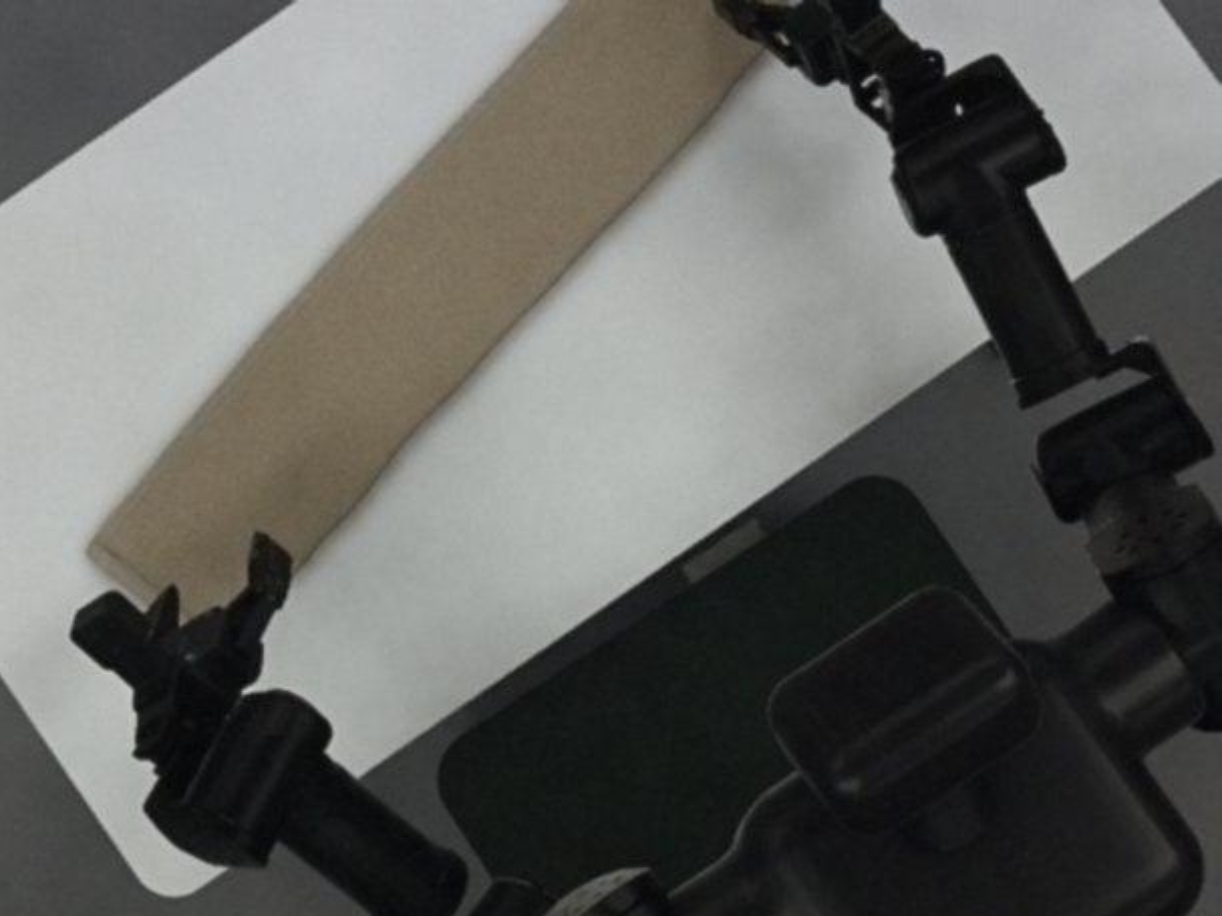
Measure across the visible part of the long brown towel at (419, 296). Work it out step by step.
True size ≈ 16.3 cm
Edge pixels: (350, 233), (485, 356)
Size in the image = sqrt((485 - 350)^2 + (356 - 233)^2) = 183 px
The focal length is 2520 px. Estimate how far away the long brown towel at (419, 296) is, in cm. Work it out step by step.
Distance from the camera = focal length * true size / size in the image = 2520 * 16.3 / 183 = 224.5 cm
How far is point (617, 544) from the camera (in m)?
2.233
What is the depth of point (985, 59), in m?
2.015
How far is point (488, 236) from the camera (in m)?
2.243
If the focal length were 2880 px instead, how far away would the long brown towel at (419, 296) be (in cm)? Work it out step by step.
Distance from the camera = focal length * true size / size in the image = 2880 * 16.3 / 183 = 256.5 cm
